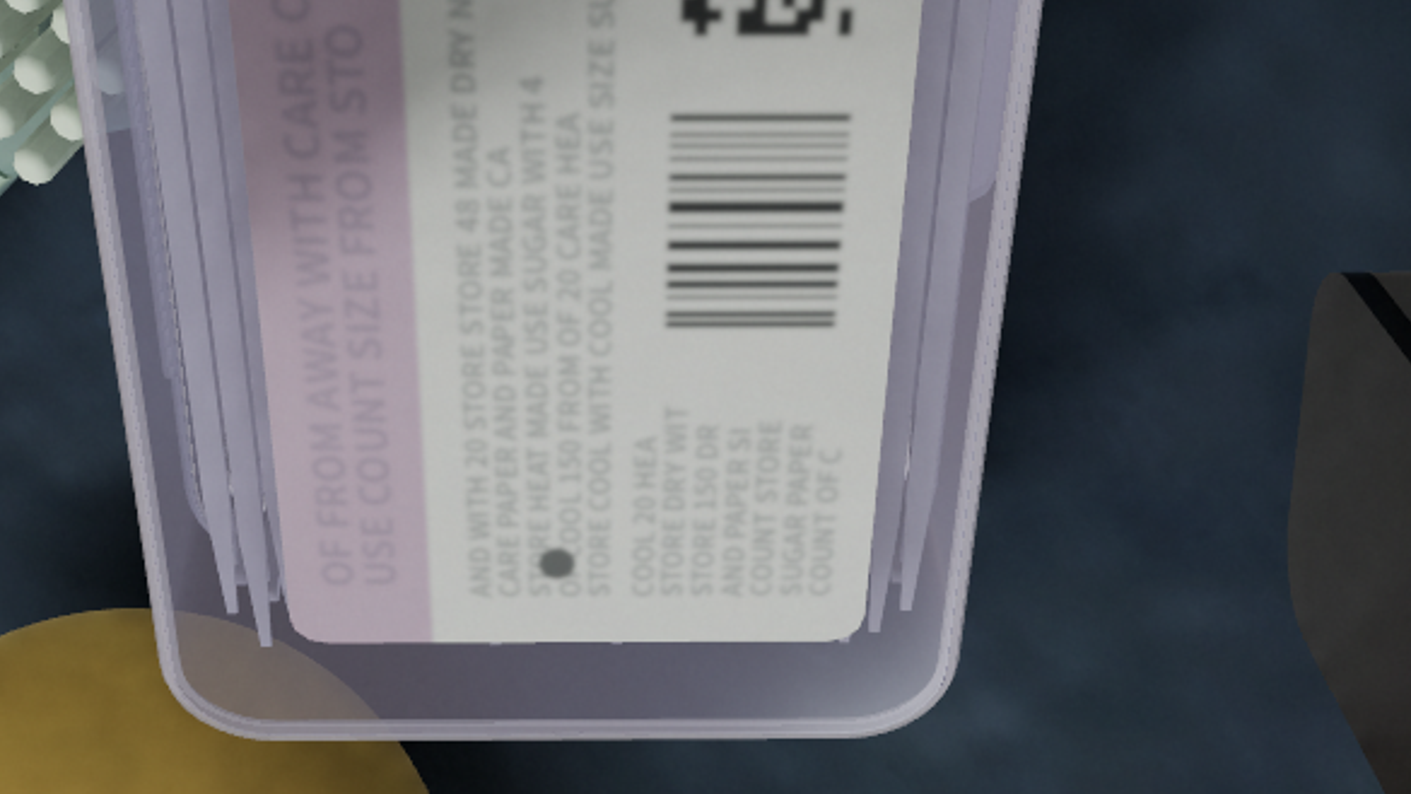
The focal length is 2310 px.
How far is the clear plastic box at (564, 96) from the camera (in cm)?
14.1
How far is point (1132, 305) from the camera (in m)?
0.175
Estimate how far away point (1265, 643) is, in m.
0.187
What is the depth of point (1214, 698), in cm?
19.2
